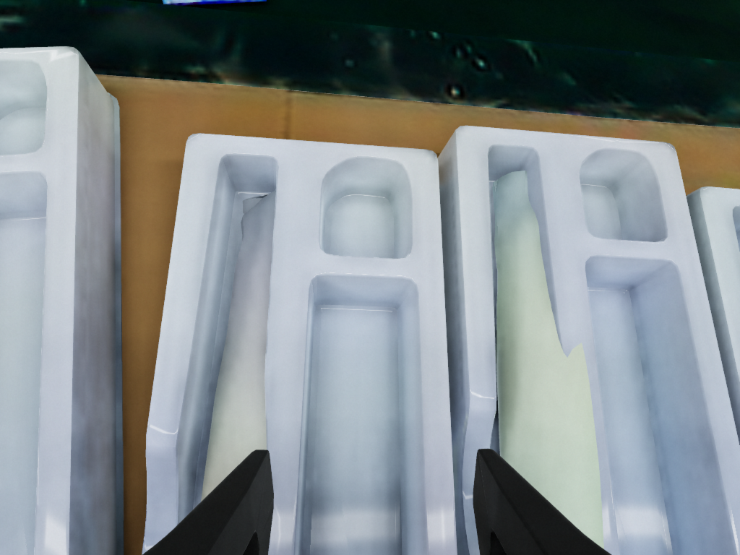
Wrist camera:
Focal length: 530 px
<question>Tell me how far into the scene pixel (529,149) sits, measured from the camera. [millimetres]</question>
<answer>Approximately 226 millimetres.</answer>
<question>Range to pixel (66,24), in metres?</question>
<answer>Close to 0.260 metres.</answer>
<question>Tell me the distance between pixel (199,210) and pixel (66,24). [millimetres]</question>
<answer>approx 147 millimetres</answer>
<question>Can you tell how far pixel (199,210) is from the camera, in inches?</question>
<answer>About 7.7 inches from the camera.</answer>
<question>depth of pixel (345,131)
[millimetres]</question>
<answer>The camera is 257 millimetres from pixel (345,131).</answer>
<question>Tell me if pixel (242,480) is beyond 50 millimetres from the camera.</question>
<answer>yes</answer>
